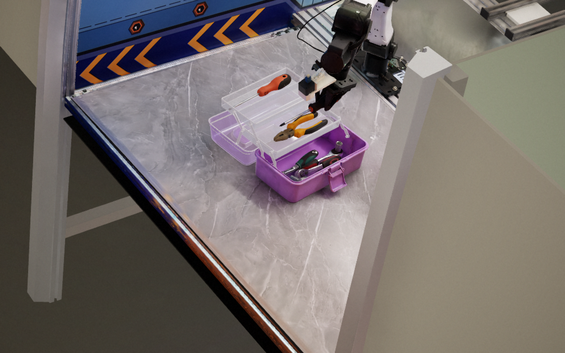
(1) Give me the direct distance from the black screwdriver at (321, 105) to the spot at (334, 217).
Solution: ~28 centimetres
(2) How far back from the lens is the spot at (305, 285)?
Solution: It's 422 centimetres away.
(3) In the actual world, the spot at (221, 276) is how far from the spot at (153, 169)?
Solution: 38 centimetres
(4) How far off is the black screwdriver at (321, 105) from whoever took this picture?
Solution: 448 centimetres or so.
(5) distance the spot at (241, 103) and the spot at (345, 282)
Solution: I get 56 centimetres.
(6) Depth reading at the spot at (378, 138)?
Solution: The depth is 468 centimetres.
